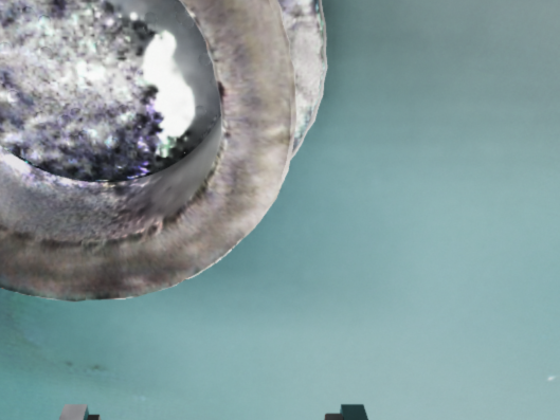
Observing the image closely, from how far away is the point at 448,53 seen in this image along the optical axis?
0.539ft

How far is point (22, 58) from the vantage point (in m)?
0.142

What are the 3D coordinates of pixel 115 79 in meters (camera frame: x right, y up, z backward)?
(-0.040, 0.032, -0.147)

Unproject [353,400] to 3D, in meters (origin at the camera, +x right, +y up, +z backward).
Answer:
(0.027, -0.071, -0.228)

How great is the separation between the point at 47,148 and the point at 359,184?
88 mm

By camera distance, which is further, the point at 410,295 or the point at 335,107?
the point at 410,295

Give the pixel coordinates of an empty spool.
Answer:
[43, 245]

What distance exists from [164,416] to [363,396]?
7.4 centimetres

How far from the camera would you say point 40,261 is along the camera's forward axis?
0.443 feet

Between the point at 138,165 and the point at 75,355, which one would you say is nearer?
the point at 138,165

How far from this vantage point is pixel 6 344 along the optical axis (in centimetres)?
20.1

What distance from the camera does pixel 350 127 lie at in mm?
172

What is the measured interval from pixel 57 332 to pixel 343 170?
0.109m

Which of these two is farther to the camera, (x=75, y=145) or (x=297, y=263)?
(x=297, y=263)

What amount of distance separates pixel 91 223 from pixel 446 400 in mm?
154

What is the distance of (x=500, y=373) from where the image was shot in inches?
8.91

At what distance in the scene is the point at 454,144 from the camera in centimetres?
17.8

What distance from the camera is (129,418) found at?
22.4 cm
